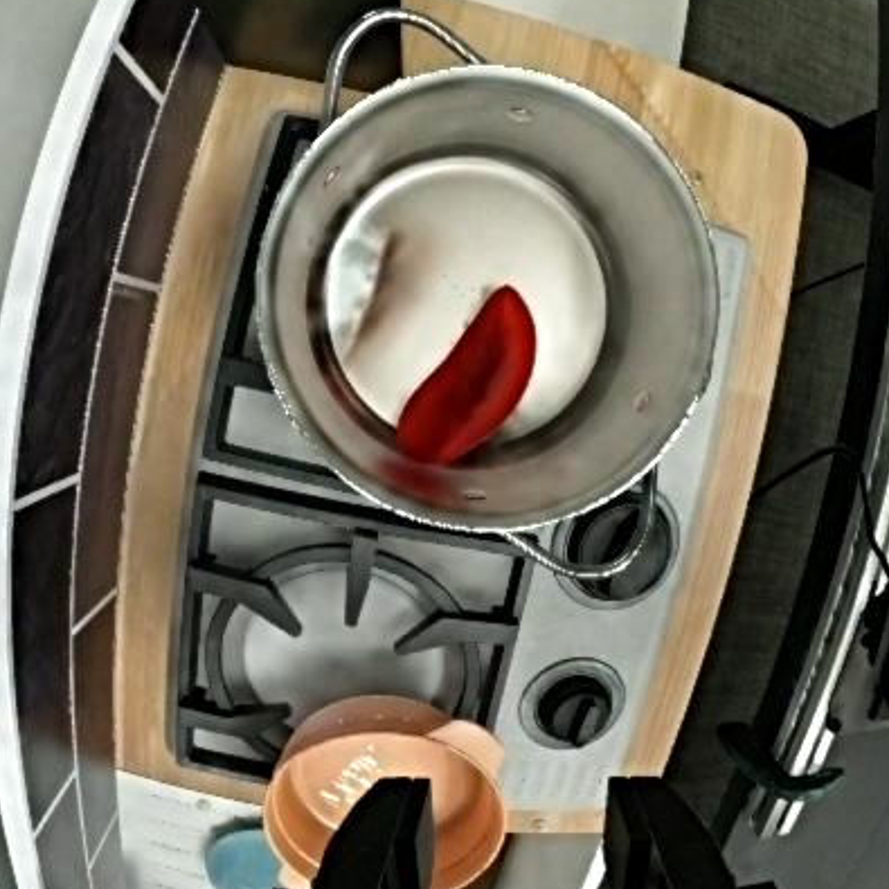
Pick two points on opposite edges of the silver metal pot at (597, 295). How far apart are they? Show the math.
True size ≈ 13.0 cm
Opposite edges: (270, 210), (708, 375)
Size in pixels = √((708 − 270)² + (375 − 210)²) = 468 px
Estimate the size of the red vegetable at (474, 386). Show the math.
True size ≈ 6.3 cm
Opposite edges: (416, 461), (532, 315)
Size in pixels = √((532 − 416)² + (461 − 315)²) = 186 px
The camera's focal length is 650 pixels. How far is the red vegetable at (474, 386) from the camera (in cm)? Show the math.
Depth = focal length × true size / size in pixels = 650 × 6.3 / 186 = 22.0 cm
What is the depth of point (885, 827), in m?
0.365
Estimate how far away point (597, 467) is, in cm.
18.9
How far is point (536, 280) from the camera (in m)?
0.231
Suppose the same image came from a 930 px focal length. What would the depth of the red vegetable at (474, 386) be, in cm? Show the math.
Depth = focal length × true size / size in pixels = 930 × 6.3 / 186 = 31.5 cm
